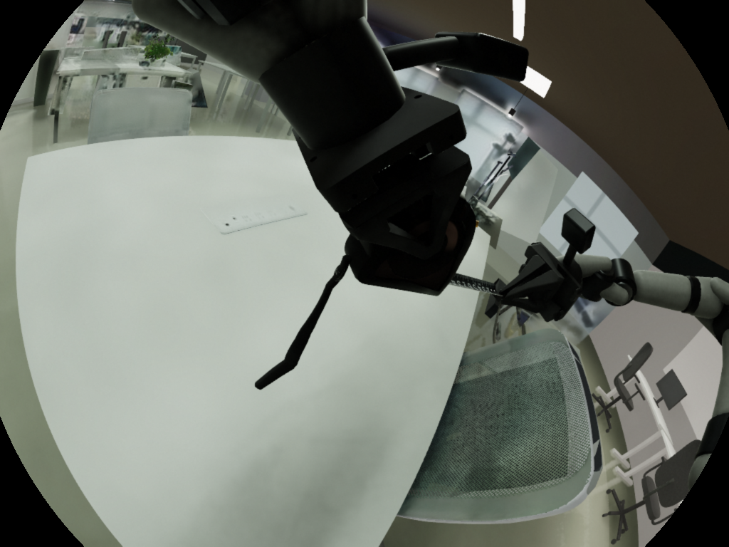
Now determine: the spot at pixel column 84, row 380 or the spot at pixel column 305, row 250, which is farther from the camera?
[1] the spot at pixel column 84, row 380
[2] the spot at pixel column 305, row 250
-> [2]
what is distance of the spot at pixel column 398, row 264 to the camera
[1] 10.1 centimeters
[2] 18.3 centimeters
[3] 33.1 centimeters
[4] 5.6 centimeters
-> [2]
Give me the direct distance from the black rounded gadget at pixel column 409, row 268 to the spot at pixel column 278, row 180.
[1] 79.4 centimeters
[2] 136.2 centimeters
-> [1]
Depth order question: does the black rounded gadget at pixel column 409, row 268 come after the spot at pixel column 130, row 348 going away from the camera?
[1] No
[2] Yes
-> [1]
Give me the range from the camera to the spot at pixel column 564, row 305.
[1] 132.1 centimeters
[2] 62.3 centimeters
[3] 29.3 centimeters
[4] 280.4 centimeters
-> [3]
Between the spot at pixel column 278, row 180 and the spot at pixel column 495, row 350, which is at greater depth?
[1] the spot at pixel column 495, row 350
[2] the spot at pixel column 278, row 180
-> [2]
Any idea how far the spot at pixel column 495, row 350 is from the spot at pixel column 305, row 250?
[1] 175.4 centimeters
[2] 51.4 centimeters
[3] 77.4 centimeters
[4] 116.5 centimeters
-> [2]
